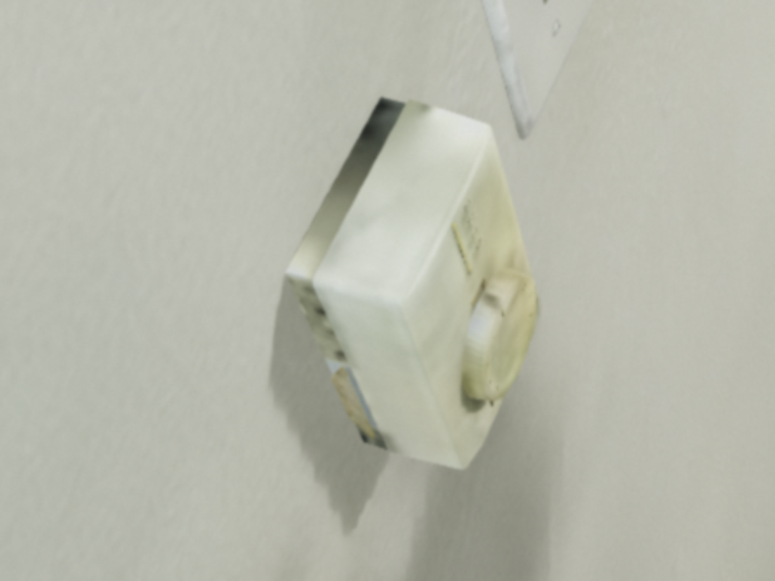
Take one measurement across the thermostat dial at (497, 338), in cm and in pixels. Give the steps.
Real size ≈ 4.4 cm
Endpoints: (483, 399), (515, 270)
Apparent size = √((515 - 483)² + (399 - 270)²) = 133 px
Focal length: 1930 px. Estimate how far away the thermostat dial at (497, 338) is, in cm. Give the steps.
Distance = focal length · real size / apparent size = 1930 · 4.4 / 133 = 63.8 cm
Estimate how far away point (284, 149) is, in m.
0.562
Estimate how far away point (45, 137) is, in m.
0.448
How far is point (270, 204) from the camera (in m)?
0.562
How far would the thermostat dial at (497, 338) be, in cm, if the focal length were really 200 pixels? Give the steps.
Distance = focal length · real size / apparent size = 200 · 4.4 / 133 = 6.6 cm
